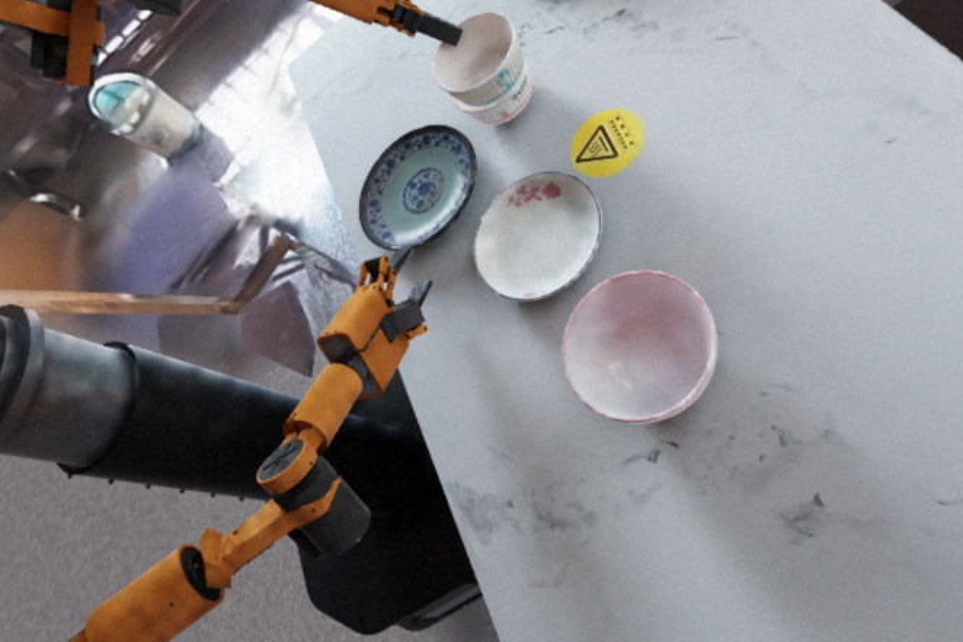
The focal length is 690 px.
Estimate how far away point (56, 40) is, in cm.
86.1
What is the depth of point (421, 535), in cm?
119.2
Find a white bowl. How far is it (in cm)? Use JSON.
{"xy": [479, 74], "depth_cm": 88.6}
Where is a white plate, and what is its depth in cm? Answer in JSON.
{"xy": [511, 243], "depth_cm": 86.7}
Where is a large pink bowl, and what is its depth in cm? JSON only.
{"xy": [632, 376], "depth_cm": 72.0}
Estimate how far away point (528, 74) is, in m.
0.906
